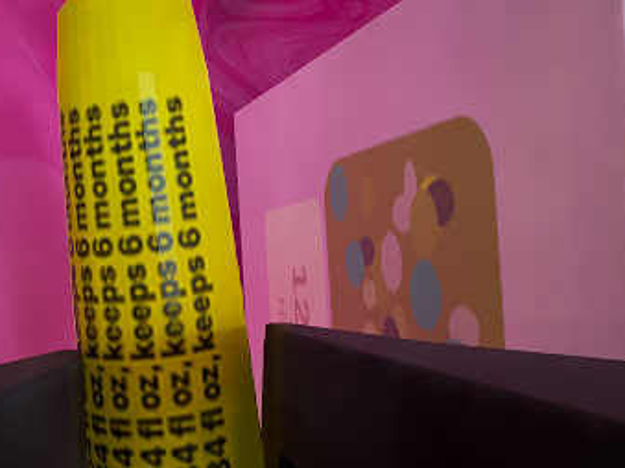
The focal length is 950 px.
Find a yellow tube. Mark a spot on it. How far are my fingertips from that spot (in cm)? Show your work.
Where the fingertips would meet: pixel (176, 403), depth ≈ 9.3 cm
Yellow tube: pixel (188, 341), depth ≈ 8.2 cm
Ahead = object depth - fingertip depth = 8.2 - 9.3 = -1.1 cm
Right of the fingertips ≈ 0.1 cm
Down from the fingertips ≈ -0.7 cm
Distance = √(ahead² + right² + down²) = √((-1.1)² + 0.1² + (-0.7)²) = 1.3 cm
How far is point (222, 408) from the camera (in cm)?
8.3
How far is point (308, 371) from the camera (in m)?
0.063
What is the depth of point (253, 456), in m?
0.086
